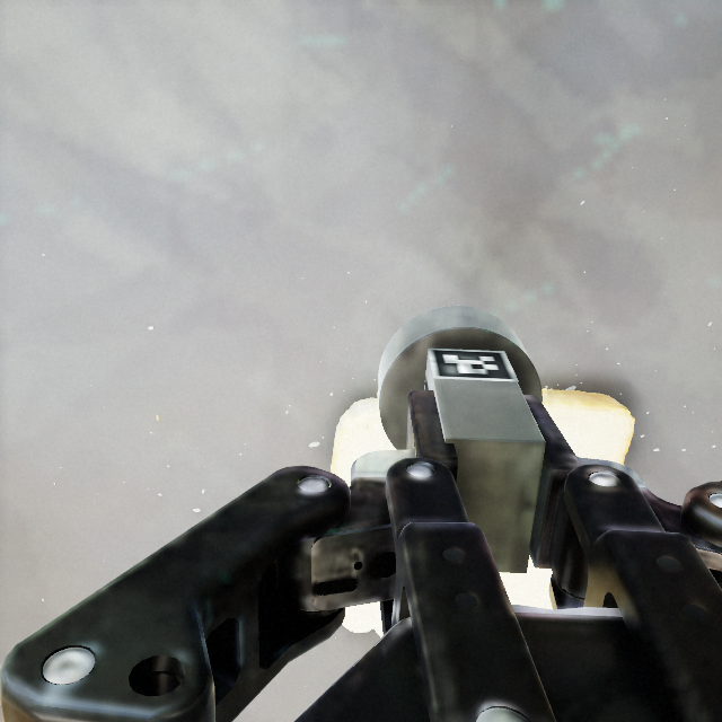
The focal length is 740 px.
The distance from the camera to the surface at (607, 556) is 101mm.
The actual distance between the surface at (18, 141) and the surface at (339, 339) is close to 118mm.
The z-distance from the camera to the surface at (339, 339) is 251mm.
